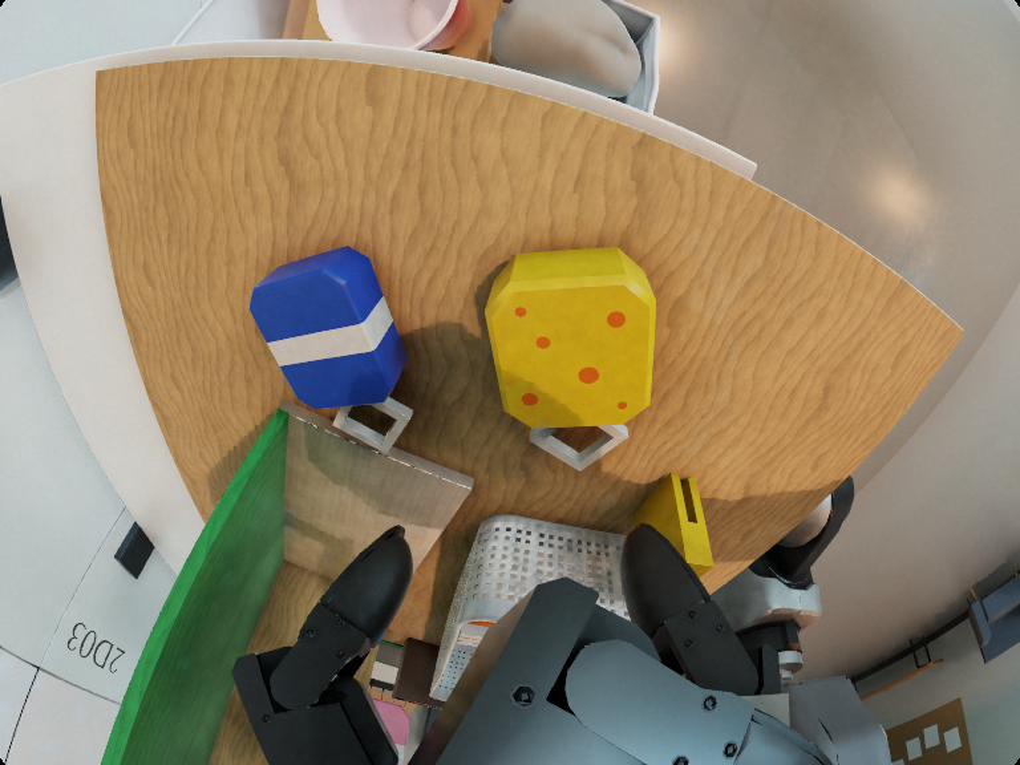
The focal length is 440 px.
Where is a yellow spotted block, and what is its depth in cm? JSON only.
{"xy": [583, 324], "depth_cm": 11.4}
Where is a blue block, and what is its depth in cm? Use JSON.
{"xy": [343, 332], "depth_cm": 12.8}
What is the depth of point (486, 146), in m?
0.109
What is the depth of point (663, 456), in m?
0.175
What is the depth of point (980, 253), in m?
0.677
